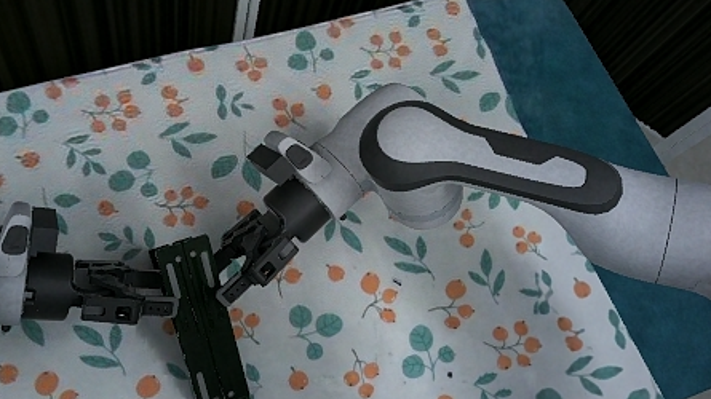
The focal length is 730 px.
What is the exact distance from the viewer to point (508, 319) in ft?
3.429

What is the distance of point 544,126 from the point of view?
3.860 feet

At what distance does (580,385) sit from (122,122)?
0.734 meters

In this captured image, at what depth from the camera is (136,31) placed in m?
1.454

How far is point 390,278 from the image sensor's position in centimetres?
102.6

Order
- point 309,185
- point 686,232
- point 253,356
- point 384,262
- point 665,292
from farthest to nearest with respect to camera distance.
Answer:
1. point 665,292
2. point 384,262
3. point 253,356
4. point 309,185
5. point 686,232

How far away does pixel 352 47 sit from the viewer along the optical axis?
1149 mm

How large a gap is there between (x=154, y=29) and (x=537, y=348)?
97.8 cm

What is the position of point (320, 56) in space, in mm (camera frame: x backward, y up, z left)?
(-1130, 223, 55)

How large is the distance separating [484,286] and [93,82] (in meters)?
0.633

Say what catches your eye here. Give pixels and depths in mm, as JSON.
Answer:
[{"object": "black folding stand", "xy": [194, 280], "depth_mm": 847}]

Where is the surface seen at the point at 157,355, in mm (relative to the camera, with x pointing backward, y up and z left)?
(-917, -198, 251)

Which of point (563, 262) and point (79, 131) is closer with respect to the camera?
point (79, 131)

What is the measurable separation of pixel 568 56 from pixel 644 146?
189 mm

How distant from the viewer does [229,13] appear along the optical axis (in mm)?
1589

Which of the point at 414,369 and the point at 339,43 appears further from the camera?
the point at 339,43

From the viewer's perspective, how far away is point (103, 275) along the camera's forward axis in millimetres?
828

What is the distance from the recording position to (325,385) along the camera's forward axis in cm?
95.4
